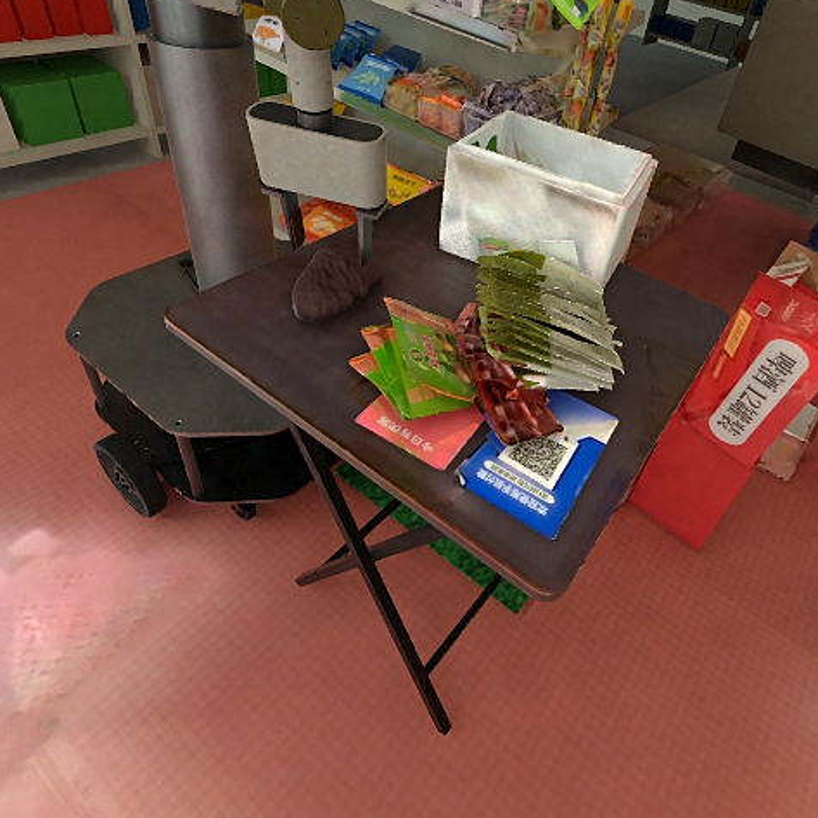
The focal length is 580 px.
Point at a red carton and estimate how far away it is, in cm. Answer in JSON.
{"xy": [682, 469], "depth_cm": 135.2}
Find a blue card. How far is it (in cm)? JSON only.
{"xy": [542, 466], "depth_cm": 63.6}
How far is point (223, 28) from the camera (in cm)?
88.4
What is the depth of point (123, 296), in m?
1.277
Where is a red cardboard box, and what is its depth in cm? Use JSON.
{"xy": [784, 325], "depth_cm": 102.0}
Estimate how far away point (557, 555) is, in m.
0.558
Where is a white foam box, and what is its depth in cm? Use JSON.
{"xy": [588, 206], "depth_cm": 80.2}
